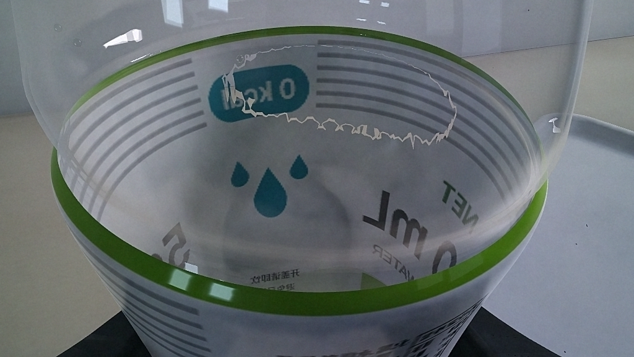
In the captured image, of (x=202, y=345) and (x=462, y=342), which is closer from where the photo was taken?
(x=202, y=345)

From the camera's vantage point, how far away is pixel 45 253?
0.25 metres

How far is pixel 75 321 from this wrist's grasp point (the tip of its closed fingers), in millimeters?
148

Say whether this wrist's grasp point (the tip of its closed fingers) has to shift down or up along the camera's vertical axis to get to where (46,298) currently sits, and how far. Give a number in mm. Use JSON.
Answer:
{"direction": "down", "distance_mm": 25}

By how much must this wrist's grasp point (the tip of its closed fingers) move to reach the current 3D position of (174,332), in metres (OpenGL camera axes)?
(-0.012, 0.016, 0.071)

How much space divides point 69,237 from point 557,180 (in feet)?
1.00

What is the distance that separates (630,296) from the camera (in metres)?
0.23

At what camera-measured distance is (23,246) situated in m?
0.25

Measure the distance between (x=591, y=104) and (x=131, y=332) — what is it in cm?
43.2

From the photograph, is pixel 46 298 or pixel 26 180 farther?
pixel 26 180

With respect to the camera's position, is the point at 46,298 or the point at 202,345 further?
the point at 46,298

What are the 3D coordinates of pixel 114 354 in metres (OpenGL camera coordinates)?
(-0.034, -0.030, -0.079)

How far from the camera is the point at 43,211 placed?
277mm

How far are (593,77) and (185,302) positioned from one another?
0.51m

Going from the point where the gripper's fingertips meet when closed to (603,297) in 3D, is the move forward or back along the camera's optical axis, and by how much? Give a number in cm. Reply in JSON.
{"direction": "forward", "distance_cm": 10.9}

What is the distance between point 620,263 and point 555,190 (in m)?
0.06

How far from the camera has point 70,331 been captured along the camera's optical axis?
21.3cm

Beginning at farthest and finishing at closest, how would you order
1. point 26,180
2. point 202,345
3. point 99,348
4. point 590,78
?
point 590,78 > point 26,180 > point 99,348 > point 202,345

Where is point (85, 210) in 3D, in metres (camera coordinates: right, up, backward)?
(-0.025, -0.004, -0.051)

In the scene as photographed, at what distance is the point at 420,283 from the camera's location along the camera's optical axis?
0.148 ft

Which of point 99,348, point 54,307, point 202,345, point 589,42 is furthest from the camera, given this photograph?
point 589,42

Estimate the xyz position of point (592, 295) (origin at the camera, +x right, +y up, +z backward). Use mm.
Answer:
(138, -58, -233)

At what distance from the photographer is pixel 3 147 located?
330 mm

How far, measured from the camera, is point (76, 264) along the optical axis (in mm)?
245

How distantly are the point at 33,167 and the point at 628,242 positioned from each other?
1.224ft

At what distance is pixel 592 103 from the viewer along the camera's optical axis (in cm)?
40.7
